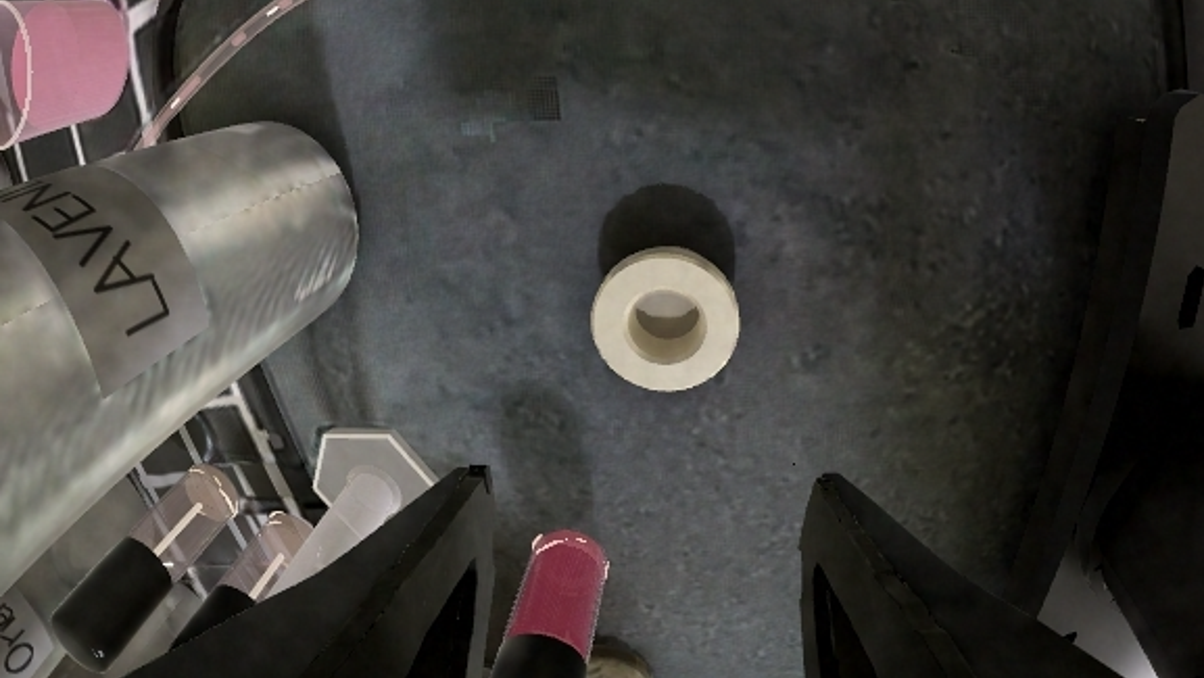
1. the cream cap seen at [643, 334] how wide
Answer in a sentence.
I'd estimate 34 millimeters.
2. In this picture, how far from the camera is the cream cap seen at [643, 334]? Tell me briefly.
About 168 millimeters from the camera.
